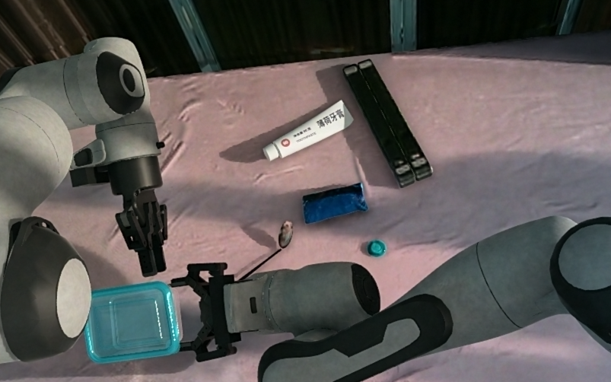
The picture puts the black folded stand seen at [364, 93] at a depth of 1.201 m.
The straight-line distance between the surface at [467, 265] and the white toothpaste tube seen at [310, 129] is 0.516 m.
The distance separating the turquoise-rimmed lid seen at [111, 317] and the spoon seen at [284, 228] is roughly 0.315 m.
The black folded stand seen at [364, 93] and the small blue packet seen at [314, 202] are 0.241 m apart.
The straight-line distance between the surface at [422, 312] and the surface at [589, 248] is 0.202 m.
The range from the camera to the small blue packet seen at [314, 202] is 1.106 m.
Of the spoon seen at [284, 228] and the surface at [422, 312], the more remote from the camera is the spoon seen at [284, 228].
